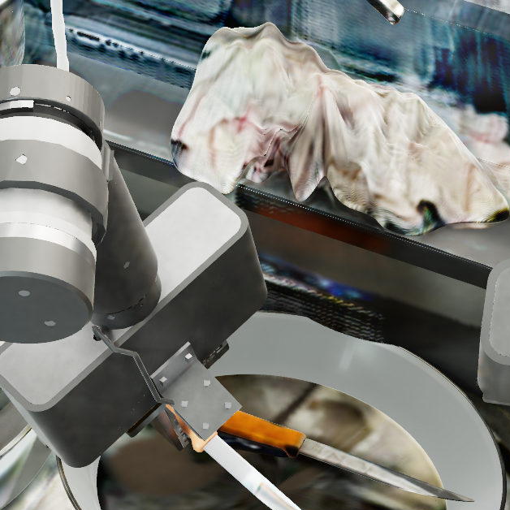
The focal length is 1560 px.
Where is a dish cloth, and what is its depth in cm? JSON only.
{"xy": [302, 108], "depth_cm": 92.9}
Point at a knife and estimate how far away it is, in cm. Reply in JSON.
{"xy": [260, 481], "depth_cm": 87.4}
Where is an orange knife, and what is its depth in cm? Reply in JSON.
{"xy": [244, 428], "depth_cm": 98.9}
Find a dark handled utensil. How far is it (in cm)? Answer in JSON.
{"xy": [234, 443], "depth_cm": 98.7}
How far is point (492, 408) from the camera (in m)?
1.036
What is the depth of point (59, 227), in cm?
60.0
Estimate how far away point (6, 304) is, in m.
0.602
